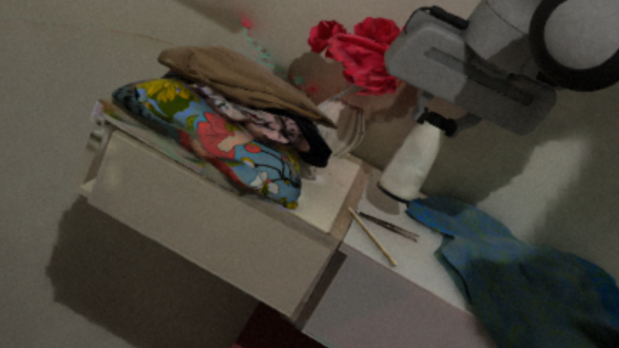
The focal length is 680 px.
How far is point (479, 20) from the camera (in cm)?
74.4
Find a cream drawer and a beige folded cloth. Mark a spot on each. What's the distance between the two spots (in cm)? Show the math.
Cream drawer: at (197, 215), depth ≈ 78.4 cm
Beige folded cloth: at (218, 75), depth ≈ 81.0 cm
Gap in the image plane ≈ 16.6 cm
Depth gap = 81.0 − 78.4 = 2.6 cm
Straight-line distance = √(gap in the image plane² + depth gap²) = √(16.6² + 2.6²) = 16.8 cm
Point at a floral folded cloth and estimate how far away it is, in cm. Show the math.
Location: (198, 125)
Edges: (139, 81), (300, 190)
Apparent size = √((300 − 139)² + (190 − 81)²) = 194 px
Real size ≈ 22.4 cm
Distance from the camera = focal length × real size / apparent size = 680 × 22.4 / 194 = 78.5 cm
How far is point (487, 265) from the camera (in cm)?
83.5
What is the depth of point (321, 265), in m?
0.76
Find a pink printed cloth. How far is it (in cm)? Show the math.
Location: (265, 122)
Edges: (204, 100), (306, 140)
Apparent size = √((306 − 204)² + (140 − 100)²) = 110 px
Real size ≈ 12.7 cm
Distance from the camera = focal length × real size / apparent size = 680 × 12.7 / 110 = 78.5 cm
